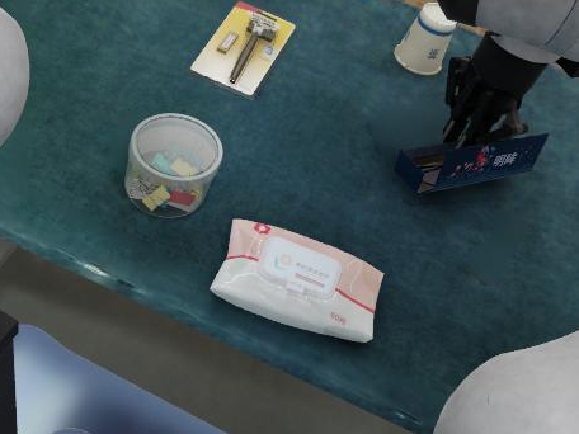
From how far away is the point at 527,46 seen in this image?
0.749 meters

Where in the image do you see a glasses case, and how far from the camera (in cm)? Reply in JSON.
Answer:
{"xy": [509, 157], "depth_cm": 87.6}

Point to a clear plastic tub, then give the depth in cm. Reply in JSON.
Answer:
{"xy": [170, 204], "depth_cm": 75.0}

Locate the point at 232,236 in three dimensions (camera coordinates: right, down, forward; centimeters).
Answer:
(-5.9, 2.0, 74.6)

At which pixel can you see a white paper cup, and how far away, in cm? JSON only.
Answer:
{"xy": [428, 26], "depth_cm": 100.5}

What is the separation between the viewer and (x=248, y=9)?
3.382ft

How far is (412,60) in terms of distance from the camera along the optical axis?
1043 mm

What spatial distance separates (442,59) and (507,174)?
0.243 meters

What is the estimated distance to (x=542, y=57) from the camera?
0.758 metres

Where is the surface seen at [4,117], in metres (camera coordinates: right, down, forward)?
(-0.141, -0.049, 0.345)

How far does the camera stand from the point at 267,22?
1024 mm

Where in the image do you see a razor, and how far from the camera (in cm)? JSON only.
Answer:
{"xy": [236, 59], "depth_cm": 93.6}

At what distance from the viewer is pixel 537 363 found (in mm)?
290

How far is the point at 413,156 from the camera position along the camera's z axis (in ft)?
2.903

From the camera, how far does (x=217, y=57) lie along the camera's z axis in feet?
3.126
